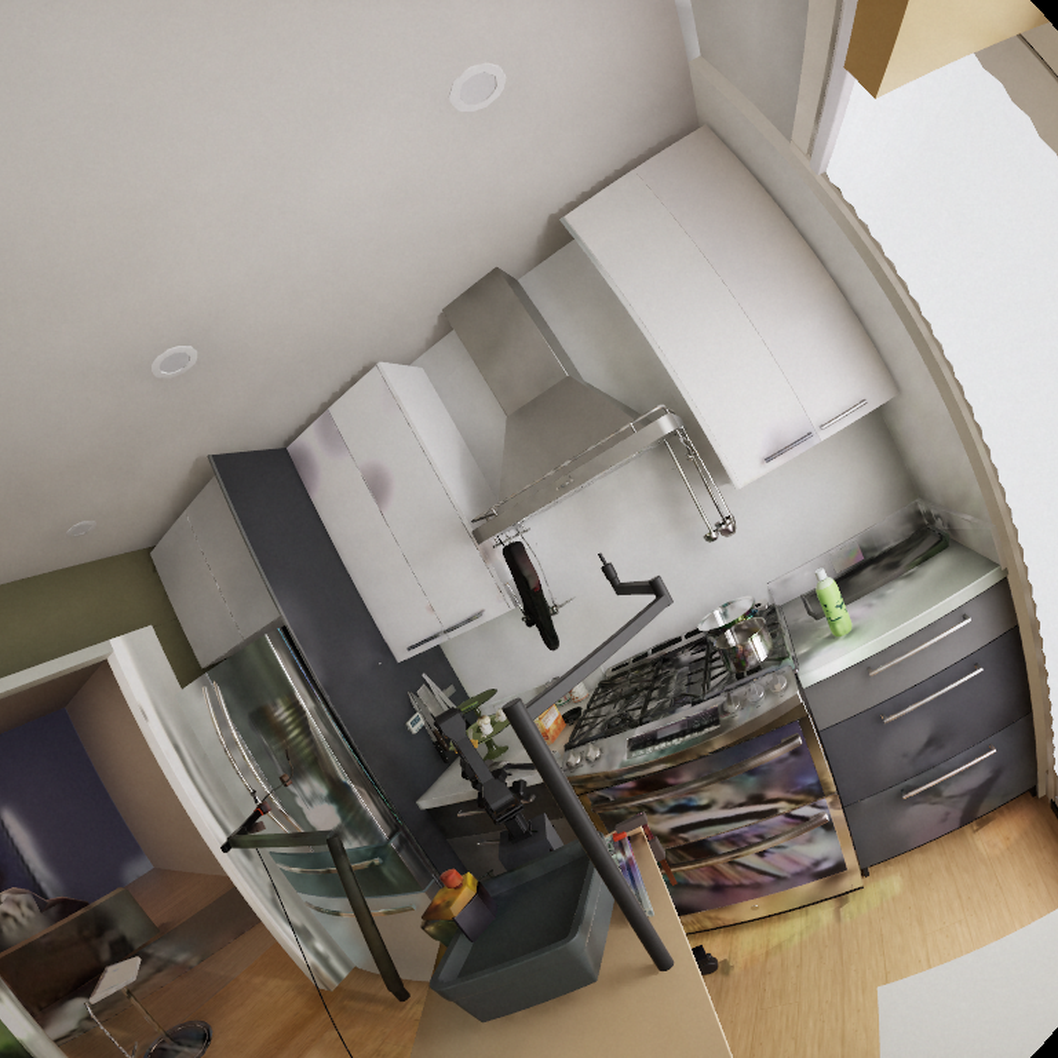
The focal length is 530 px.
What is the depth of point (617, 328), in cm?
187.2
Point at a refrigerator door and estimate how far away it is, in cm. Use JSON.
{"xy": [276, 675], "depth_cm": 178.7}
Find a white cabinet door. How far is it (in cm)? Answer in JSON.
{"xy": [768, 266], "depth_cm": 131.5}
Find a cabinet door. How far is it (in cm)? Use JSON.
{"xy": [340, 485], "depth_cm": 218.1}
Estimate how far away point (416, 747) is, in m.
2.047
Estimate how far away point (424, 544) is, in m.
2.041
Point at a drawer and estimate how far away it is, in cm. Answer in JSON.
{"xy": [868, 677], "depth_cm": 112.5}
